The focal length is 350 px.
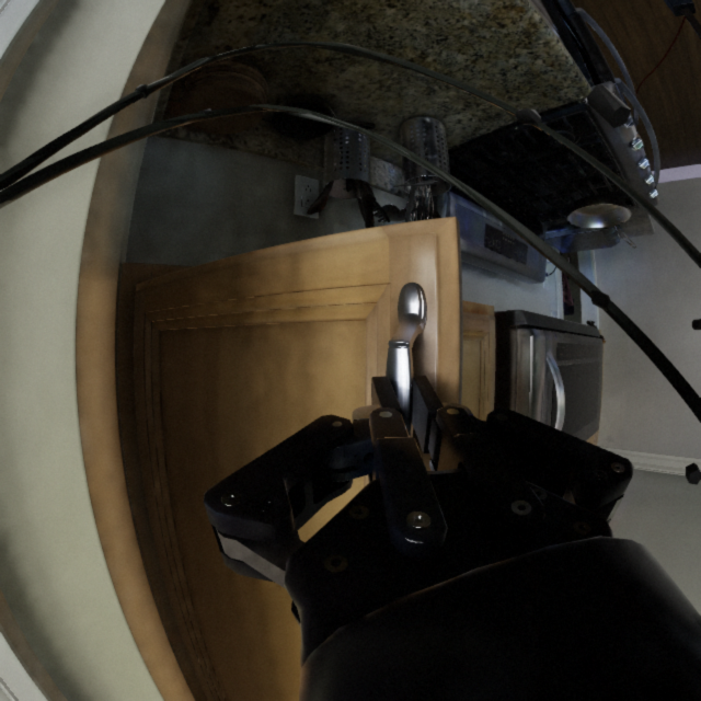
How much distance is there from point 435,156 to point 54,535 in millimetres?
875

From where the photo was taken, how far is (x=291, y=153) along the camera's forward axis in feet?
2.542

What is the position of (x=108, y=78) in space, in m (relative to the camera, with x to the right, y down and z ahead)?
(-0.094, -0.106, 0.082)

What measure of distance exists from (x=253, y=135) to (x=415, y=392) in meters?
0.821

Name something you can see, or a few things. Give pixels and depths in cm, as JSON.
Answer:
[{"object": "utensil holder", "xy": [331, 158], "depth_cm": 75.6}, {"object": "kitchen appliance", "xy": [575, 399], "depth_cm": 91.0}, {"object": "gas stove", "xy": [520, 181], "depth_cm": 95.3}]

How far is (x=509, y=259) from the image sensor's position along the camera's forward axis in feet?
3.743

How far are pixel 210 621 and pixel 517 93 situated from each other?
1.097 meters

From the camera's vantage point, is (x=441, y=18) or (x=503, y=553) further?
(x=441, y=18)

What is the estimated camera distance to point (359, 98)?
653 millimetres

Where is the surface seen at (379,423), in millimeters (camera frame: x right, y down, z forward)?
(10, 25, 117)

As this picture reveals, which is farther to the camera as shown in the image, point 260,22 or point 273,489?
point 260,22

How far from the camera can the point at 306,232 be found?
83.2 cm

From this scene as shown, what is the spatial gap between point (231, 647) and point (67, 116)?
0.506 metres

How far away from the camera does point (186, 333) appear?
301 millimetres

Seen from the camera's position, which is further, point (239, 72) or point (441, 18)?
point (239, 72)

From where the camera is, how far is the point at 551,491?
103 mm

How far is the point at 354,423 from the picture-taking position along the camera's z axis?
0.128 meters

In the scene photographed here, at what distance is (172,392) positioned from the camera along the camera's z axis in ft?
1.033
